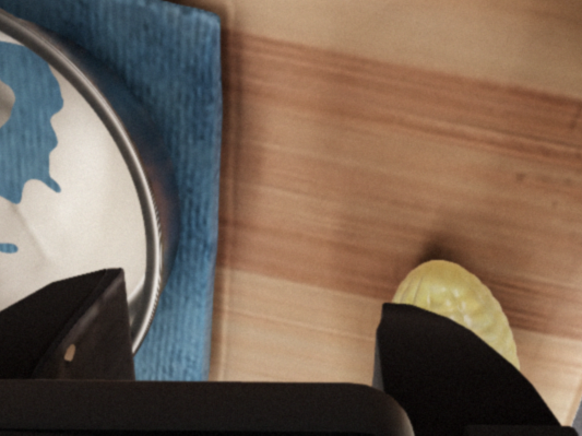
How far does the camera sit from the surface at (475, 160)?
I'd say 5.5 inches.
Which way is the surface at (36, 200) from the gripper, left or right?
Going by the photo, left.
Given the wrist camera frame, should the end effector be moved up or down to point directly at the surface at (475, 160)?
Looks like up.
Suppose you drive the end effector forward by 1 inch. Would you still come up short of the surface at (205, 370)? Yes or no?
yes
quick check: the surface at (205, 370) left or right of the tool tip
Left, no doubt.
